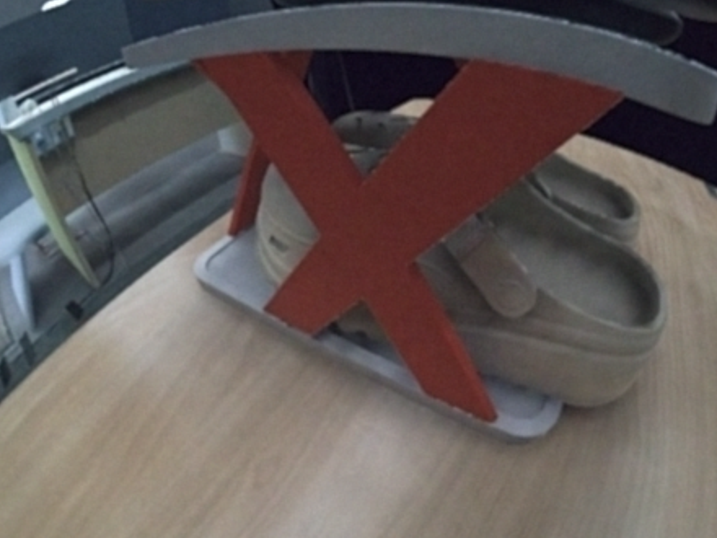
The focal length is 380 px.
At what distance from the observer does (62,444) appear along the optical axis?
15.8cm

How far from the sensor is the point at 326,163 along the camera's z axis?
126mm

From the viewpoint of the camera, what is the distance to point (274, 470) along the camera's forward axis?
15.8cm

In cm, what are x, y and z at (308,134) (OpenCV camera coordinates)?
(-1.6, -4.6, 12.2)

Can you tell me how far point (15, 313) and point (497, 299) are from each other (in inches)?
71.18

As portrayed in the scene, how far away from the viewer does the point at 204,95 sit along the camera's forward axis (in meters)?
1.38

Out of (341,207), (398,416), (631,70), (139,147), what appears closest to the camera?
(631,70)

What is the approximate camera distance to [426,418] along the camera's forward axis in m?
0.18

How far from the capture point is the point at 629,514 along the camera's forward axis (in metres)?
0.12

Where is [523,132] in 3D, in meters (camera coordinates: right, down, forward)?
(0.042, -0.034, 0.084)

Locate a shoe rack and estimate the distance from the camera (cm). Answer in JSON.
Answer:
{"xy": [421, 180], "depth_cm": 10.9}

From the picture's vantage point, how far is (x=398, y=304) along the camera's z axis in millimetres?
148

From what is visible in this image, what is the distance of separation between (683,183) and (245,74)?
1.905 feet

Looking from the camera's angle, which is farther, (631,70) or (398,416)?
(398,416)

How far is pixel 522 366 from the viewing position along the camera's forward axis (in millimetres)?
163

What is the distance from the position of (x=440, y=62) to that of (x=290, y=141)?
57.61 inches

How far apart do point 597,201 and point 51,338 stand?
5.014ft

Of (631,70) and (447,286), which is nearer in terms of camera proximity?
(631,70)
